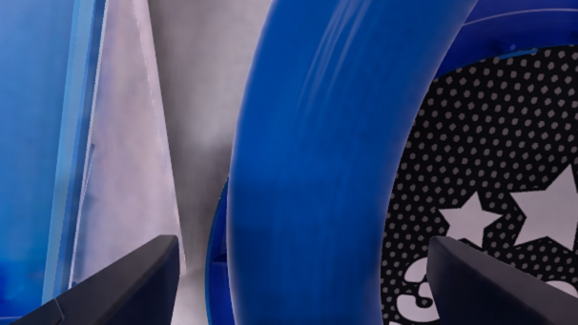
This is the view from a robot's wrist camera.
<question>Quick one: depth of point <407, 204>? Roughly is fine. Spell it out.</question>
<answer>eight inches</answer>
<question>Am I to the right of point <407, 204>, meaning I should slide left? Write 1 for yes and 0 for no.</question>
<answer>0</answer>
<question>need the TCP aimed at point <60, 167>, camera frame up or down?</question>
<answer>up</answer>
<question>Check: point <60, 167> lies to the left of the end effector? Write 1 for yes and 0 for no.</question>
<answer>1</answer>
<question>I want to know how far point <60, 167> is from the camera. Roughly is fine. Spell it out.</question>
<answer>five inches</answer>
